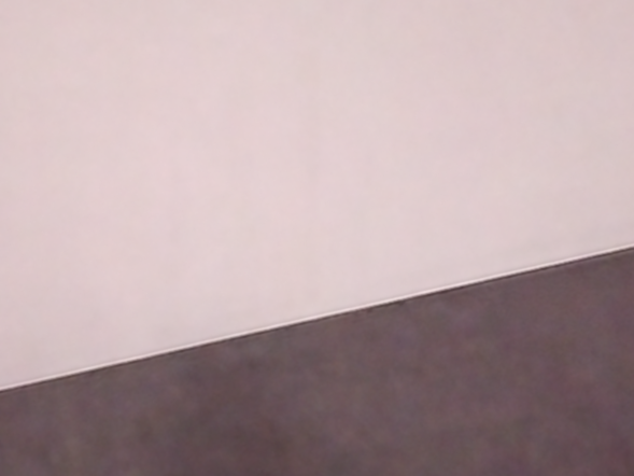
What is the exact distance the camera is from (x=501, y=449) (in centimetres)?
49.2

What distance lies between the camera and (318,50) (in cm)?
48.3

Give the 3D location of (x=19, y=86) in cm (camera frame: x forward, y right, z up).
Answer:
(43.2, -14.6, 7.4)

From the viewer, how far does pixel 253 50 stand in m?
0.468

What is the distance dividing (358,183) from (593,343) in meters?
0.179

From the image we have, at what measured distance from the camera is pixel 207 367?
1.762ft

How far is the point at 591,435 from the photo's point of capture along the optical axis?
50.3 cm

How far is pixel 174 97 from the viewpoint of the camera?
1.529 feet

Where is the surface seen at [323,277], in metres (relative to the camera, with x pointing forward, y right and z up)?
(0.574, 0.003, -0.026)

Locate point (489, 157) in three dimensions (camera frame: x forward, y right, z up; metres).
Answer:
(0.570, 0.107, 0.049)

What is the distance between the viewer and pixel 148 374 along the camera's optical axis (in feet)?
1.742

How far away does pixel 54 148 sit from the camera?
17.94 inches

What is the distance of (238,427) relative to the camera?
499 millimetres
